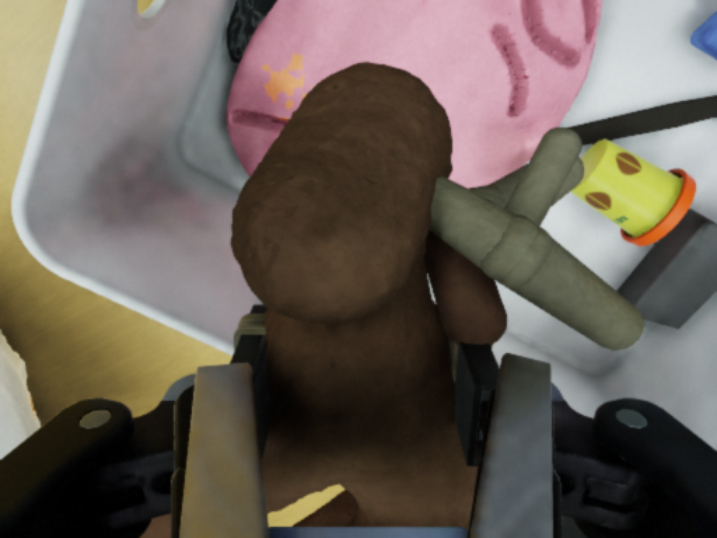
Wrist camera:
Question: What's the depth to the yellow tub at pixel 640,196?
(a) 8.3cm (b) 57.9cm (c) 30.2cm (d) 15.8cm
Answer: c

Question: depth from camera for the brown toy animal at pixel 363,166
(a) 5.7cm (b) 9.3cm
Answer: b

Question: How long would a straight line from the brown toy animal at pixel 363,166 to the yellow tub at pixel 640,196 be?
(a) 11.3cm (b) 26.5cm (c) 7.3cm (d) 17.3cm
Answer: b

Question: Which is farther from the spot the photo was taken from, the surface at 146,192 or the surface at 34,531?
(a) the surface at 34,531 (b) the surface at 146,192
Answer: b

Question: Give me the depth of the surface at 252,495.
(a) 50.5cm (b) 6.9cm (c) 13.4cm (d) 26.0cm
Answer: b

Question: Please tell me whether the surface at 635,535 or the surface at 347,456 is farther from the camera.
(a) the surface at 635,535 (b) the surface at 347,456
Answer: b

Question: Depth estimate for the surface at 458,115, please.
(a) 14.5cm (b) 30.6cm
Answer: b

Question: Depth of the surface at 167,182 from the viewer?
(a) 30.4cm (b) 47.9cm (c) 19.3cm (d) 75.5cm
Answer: a

